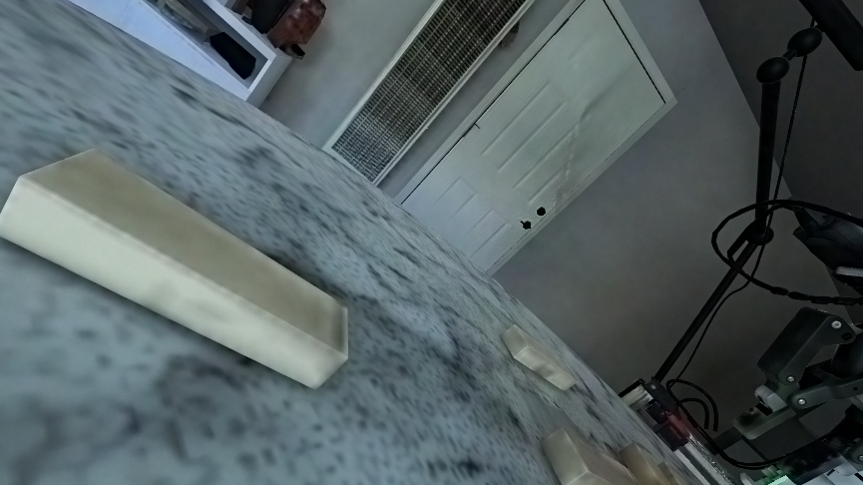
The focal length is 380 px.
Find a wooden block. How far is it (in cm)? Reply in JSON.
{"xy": [49, 204], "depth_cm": 7.2}
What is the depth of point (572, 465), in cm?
18.0
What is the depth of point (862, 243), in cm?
31.1
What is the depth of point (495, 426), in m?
0.175
